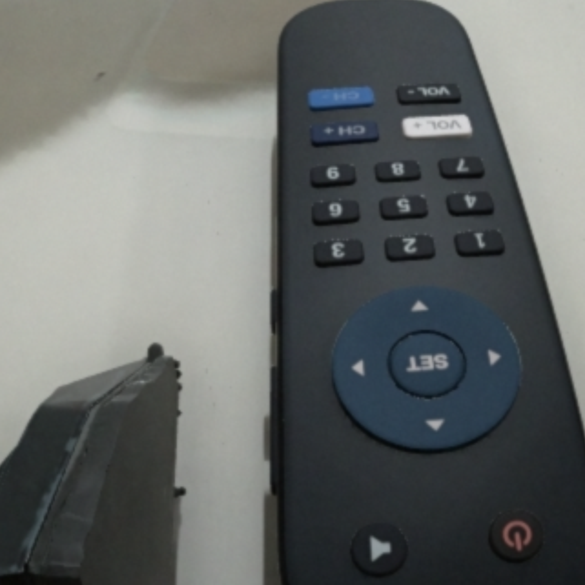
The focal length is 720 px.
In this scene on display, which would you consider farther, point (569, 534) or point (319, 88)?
point (319, 88)

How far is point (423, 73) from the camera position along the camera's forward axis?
0.452ft

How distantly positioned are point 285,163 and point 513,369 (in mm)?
55

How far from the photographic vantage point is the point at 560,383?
3.81 inches

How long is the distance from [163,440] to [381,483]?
2.9 cm

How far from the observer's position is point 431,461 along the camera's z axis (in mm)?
92

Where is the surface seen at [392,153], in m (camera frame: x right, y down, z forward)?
(0.018, -0.024, 0.125)

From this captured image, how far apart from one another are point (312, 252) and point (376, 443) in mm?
34

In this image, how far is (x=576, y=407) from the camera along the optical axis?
95 mm

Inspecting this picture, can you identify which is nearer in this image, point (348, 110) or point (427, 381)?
point (427, 381)

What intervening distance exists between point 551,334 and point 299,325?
37mm

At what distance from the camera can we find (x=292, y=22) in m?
0.153

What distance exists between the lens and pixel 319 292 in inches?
4.30

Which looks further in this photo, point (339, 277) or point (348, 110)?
point (348, 110)

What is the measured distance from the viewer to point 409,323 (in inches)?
4.07

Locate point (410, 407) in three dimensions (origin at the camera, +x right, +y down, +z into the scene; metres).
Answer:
(0.016, 0.016, 0.096)

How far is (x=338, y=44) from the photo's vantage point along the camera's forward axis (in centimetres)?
14.6

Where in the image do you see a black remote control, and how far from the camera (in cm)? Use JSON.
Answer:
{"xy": [410, 533], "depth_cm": 8.6}
